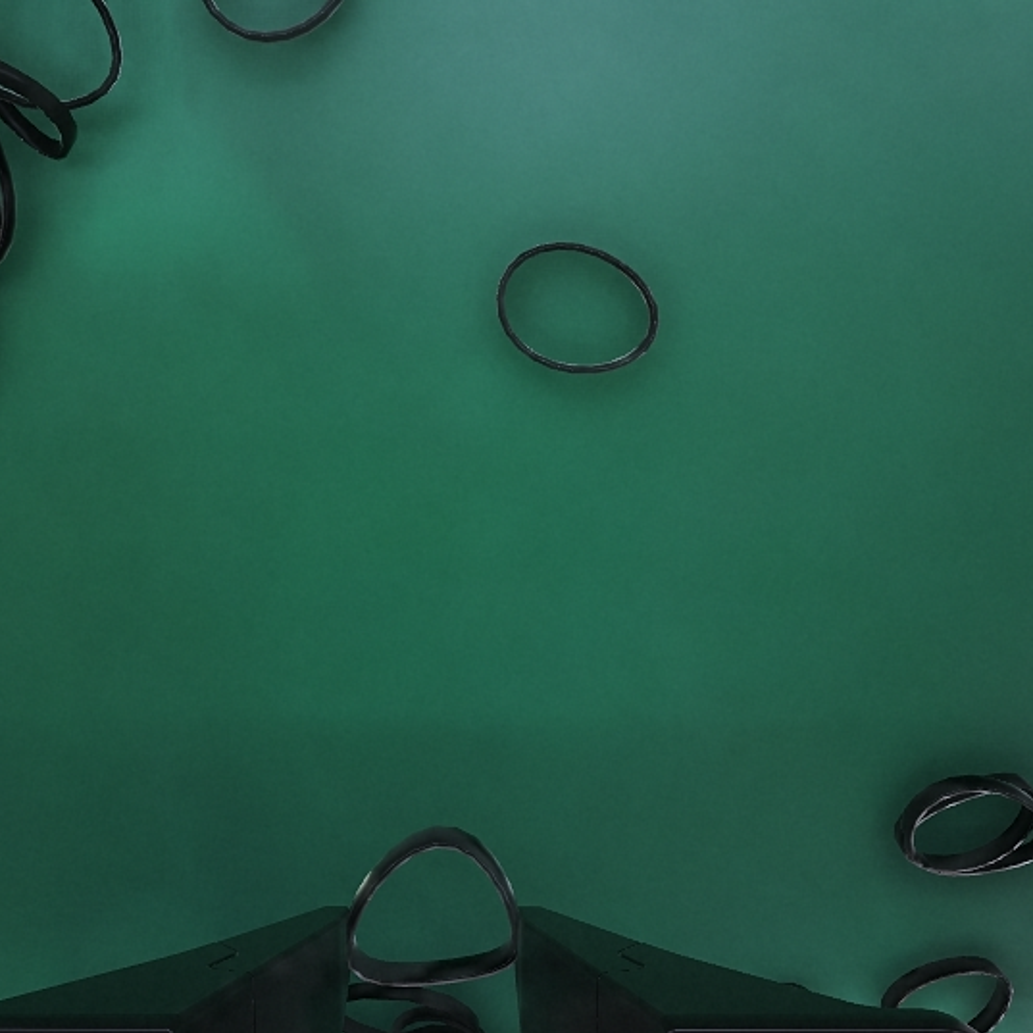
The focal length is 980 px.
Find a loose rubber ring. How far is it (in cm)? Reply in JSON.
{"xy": [410, 978], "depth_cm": 15.0}
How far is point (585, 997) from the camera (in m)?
0.10
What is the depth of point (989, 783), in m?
0.20
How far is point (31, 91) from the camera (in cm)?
15.3
